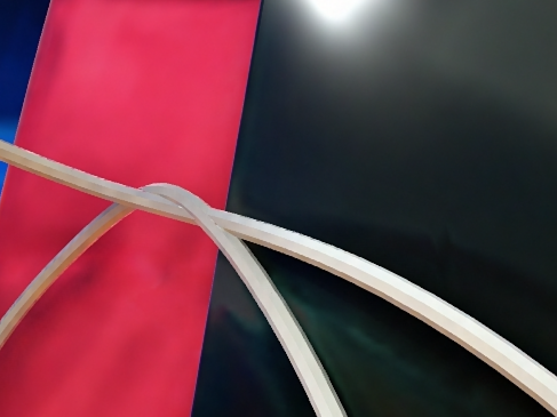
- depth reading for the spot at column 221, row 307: 95 mm
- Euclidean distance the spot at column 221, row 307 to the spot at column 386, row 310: 27 mm
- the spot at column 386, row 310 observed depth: 80 mm
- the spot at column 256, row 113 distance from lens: 101 mm
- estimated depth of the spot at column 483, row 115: 80 mm
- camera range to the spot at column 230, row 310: 94 mm
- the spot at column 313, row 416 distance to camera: 82 mm
